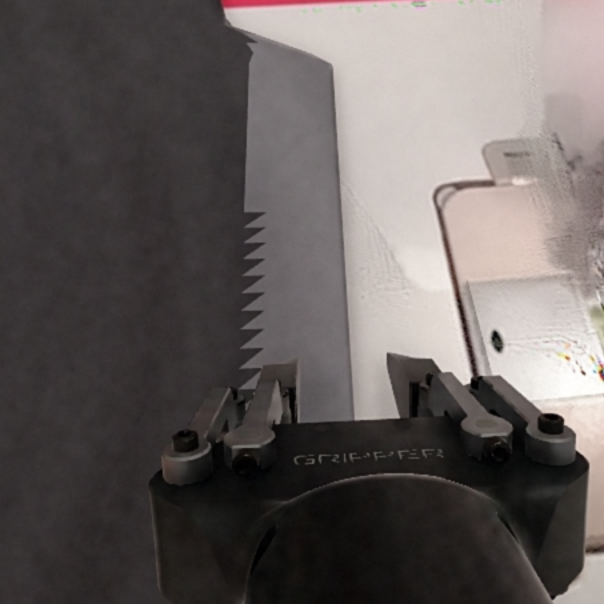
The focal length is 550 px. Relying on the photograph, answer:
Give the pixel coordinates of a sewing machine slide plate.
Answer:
[544, 314]

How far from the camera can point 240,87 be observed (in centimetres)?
32.7

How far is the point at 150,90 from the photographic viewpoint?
0.326 metres

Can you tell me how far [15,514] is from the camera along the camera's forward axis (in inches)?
8.73

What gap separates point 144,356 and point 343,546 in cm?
18.9

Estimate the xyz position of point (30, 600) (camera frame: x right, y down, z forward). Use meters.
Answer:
(-0.097, 0.106, 0.208)

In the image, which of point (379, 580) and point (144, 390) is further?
point (144, 390)

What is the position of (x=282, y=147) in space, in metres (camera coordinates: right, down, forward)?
(-0.011, -0.086, 0.305)

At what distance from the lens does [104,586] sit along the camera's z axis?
207 millimetres

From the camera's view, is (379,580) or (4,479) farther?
(4,479)

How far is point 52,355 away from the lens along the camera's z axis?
0.251m

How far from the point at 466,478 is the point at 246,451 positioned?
45mm

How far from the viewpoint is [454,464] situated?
11.6cm

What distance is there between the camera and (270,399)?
14.2 cm

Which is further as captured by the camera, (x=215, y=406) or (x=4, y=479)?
(x=4, y=479)

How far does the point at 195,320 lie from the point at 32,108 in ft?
0.568

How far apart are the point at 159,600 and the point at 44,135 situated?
24.5 cm

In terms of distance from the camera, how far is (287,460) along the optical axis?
0.403ft
